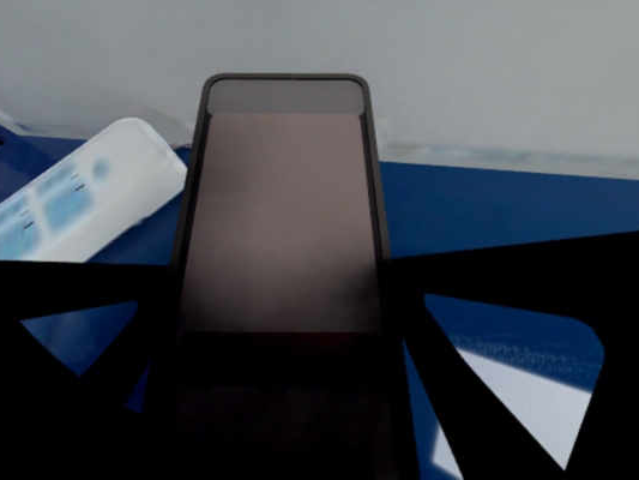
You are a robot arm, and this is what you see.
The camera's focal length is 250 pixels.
Which of the spot at pixel (609,333) and the spot at pixel (289,417) is at the front, depth-wise? the spot at pixel (609,333)
Estimate the distance from the camera to the spot at pixel (218,77). 11.3 cm
How distant is the spot at pixel (351,130) from the spot at pixel (218,77)? 6.7 cm
From where the camera stands, is the spot at pixel (636,455) or the spot at pixel (351,130) closer? the spot at pixel (636,455)
Quick one: depth of the spot at pixel (26,361)? 1.1 cm
The spot at pixel (366,203) is how far from the camera? 9.6 cm
Measure how far the spot at pixel (636,455) and the spot at pixel (609,333) are from each other. 1.2 cm
Now find how far the spot at pixel (289,417) is from the spot at pixel (26,361). 7.4 cm
